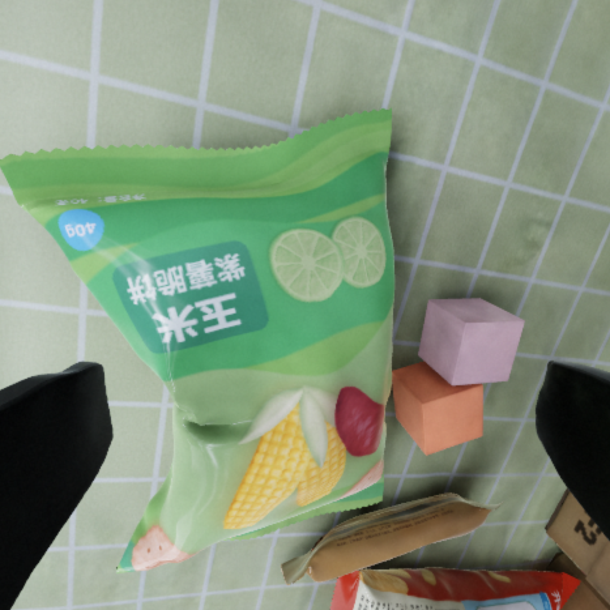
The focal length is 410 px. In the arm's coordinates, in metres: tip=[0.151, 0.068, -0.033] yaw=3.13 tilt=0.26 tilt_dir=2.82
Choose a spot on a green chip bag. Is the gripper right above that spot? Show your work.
Green chip bag: at (255, 359)
Where the gripper would land: (290, 336)
Offset right in the image ~ -0.011 m
Offset up in the image ~ -0.008 m
Image right, in the arm's axes = (cos(yaw), sin(yaw)) = (cos(3.13), sin(3.13)) = (-1.000, 0.012)
Image up, in the arm's axes = (-sin(yaw), cos(yaw)) = (-0.012, -1.000)
Move = offset right * image right + offset up * image up = -0.011 * (-1.000, 0.012) + (-0.008) * (-0.012, -1.000) = (0.011, 0.008) m
New position = tip + move = (0.151, 0.068) + (0.011, 0.008) = (0.162, 0.076) m
Distance to move = sqrt(0.011**2 + 0.008**2) = 0.014 m
Lined up (within 0.02 m)? 0.014 < 0.02, so yes
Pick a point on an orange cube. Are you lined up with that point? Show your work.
Orange cube: at (426, 408)
Where the gripper would land: (290, 336)
Offset right in the image ~ 0.080 m
Offset up in the image ~ -0.067 m
Image right, in the arm's axes = (cos(yaw), sin(yaw)) = (cos(3.13), sin(3.13)) = (-1.000, 0.012)
Image up, in the arm's axes = (-sin(yaw), cos(yaw)) = (-0.012, -1.000)
Move = offset right * image right + offset up * image up = 0.080 * (-1.000, 0.012) + (-0.067) * (-0.012, -1.000) = (-0.079, 0.068) m
New position = tip + move = (0.151, 0.068) + (-0.079, 0.068) = (0.072, 0.136) m
Distance to move = sqrt((-0.079)**2 + 0.068**2) = 0.104 m
Lined up (within 0.02 m)? 0.104 >= 0.02, so no
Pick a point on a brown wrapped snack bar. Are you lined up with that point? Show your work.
Brown wrapped snack bar: at (370, 537)
Where the gripper would land: (290, 336)
Offset right in the image ~ 0.057 m
Offset up in the image ~ -0.155 m
Image right, in the arm's axes = (cos(yaw), sin(yaw)) = (cos(3.13), sin(3.13)) = (-1.000, 0.012)
Image up, in the arm's axes = (-sin(yaw), cos(yaw)) = (-0.012, -1.000)
Move = offset right * image right + offset up * image up = 0.057 * (-1.000, 0.012) + (-0.155) * (-0.012, -1.000) = (-0.055, 0.156) m
New position = tip + move = (0.151, 0.068) + (-0.055, 0.156) = (0.096, 0.224) m
Distance to move = sqrt((-0.055)**2 + 0.156**2) = 0.165 m
Lined up (within 0.02 m)? 0.165 >= 0.02, so no
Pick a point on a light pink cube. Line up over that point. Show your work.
Light pink cube: at (480, 335)
Where the gripper would land: (290, 336)
Offset right in the image ~ 0.104 m
Offset up in the image ~ -0.029 m
Image right, in the arm's axes = (cos(yaw), sin(yaw)) = (cos(3.13), sin(3.13)) = (-1.000, 0.012)
Image up, in the arm's axes = (-sin(yaw), cos(yaw)) = (-0.012, -1.000)
Move = offset right * image right + offset up * image up = 0.104 * (-1.000, 0.012) + (-0.029) * (-0.012, -1.000) = (-0.104, 0.030) m
New position = tip + move = (0.151, 0.068) + (-0.104, 0.030) = (0.047, 0.098) m
Distance to move = sqrt((-0.104)**2 + 0.030**2) = 0.108 m
Lined up before the move (within 0.02 m)? 0.108 >= 0.02, so no
